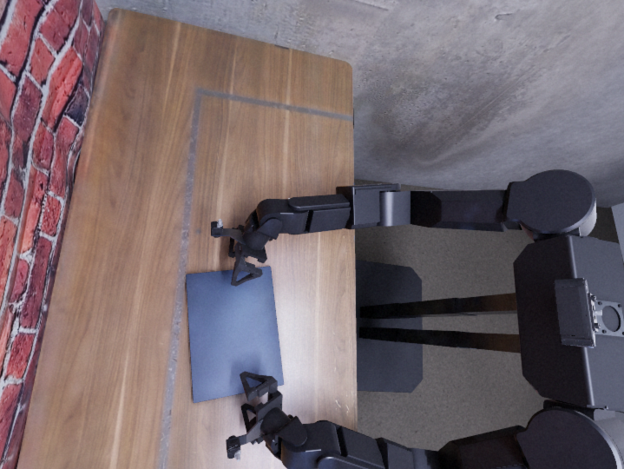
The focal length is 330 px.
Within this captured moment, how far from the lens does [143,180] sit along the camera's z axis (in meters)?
0.858

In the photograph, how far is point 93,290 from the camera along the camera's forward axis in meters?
0.765

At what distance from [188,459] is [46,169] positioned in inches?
28.20

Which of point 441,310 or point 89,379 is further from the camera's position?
point 441,310

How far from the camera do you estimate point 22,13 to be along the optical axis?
62.5 centimetres

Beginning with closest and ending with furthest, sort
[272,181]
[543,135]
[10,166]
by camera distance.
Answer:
1. [10,166]
2. [272,181]
3. [543,135]

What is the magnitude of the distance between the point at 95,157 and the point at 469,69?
4.087 ft

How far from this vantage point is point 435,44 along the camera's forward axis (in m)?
1.100

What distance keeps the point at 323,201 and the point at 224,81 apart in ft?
1.755

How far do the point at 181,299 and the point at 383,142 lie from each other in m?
1.254

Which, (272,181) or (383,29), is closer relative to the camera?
(272,181)

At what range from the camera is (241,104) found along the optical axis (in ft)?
3.250

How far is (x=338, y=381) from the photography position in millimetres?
864

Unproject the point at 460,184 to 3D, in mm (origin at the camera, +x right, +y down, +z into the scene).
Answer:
(967, -325, 2158)

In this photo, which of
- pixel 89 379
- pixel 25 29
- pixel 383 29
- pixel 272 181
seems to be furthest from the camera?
pixel 383 29

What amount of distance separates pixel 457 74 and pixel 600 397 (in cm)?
112.5

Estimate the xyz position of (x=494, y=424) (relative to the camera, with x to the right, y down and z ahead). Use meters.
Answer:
(1.056, 1.100, 1.895)

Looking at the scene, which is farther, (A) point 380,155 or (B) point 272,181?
(A) point 380,155

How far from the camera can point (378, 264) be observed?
167.3 centimetres

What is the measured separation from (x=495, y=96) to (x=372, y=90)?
51.1 cm

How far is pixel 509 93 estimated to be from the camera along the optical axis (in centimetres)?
133.1

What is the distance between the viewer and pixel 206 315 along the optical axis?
2.632ft

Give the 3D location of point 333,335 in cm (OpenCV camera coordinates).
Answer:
(5.9, 27.5, 89.2)
